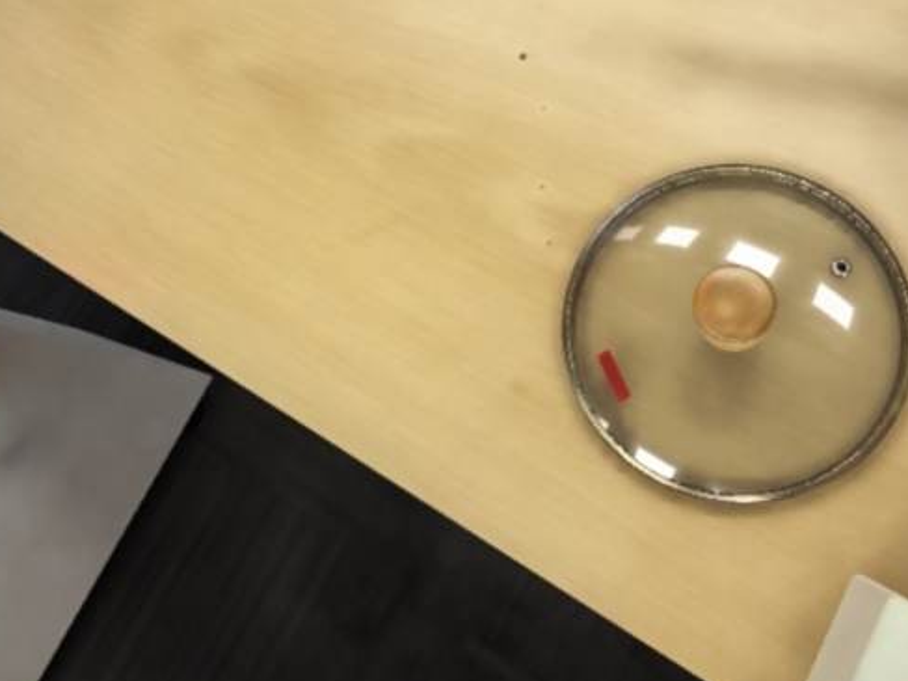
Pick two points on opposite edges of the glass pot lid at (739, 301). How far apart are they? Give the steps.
Real span ≈ 16.5 cm
Endpoints: (739, 164), (739, 503)
Span in pixels = 503 - 164 = 339 px
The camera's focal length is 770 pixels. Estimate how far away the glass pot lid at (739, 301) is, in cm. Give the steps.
Distance = focal length * real span / span in pixels = 770 * 16.5 / 339 = 37.5 cm
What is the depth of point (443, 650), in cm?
110.8
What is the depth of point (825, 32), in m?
0.416
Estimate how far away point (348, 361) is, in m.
0.421
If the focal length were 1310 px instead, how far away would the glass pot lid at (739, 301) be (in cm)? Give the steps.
Distance = focal length * real span / span in pixels = 1310 * 16.5 / 339 = 63.8 cm
